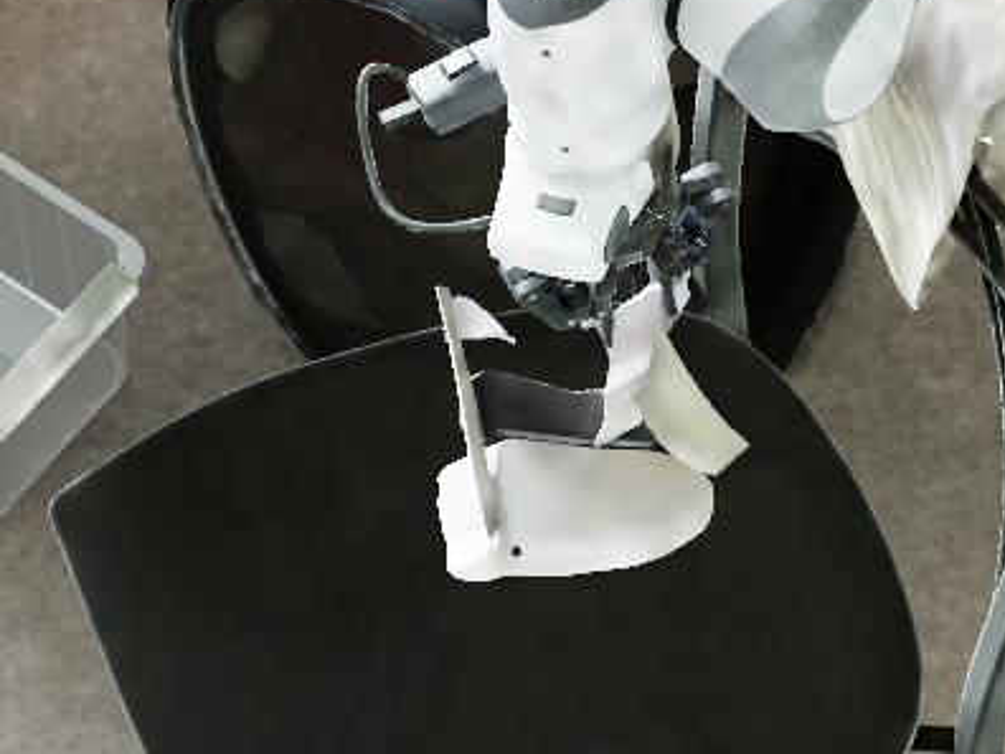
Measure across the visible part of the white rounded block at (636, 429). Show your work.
Physical span ≈ 15.2 cm
Endpoints: (464, 434), (730, 427)
Apparent span = √((730 - 464)² + (434 - 427)²) = 266 px
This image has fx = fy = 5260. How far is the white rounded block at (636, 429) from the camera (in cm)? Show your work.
Distance = focal length · physical span / apparent span = 5260 · 15.2 / 266 = 300.6 cm
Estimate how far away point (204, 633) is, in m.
3.219
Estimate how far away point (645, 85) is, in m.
2.743
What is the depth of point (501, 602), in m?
3.220
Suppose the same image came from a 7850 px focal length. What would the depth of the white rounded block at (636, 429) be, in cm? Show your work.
Distance = focal length · physical span / apparent span = 7850 · 15.2 / 266 = 448.6 cm
